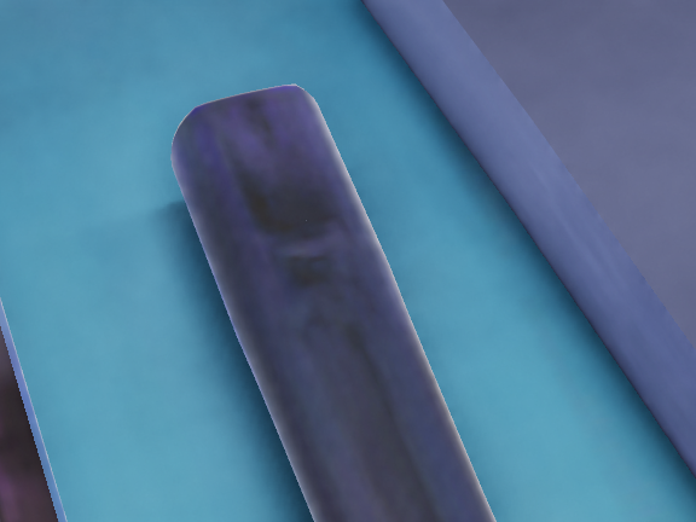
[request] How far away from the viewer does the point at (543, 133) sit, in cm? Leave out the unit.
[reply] 45.0
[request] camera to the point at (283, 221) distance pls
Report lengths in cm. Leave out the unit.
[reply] 43.7
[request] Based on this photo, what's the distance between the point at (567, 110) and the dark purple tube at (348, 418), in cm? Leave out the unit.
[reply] 8.7
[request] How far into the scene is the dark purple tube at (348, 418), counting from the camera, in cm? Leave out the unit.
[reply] 40.9
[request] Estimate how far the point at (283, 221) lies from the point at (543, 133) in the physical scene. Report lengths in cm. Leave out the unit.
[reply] 5.6
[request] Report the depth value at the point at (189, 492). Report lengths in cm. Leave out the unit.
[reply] 43.3
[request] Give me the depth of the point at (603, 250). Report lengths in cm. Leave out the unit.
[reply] 44.2
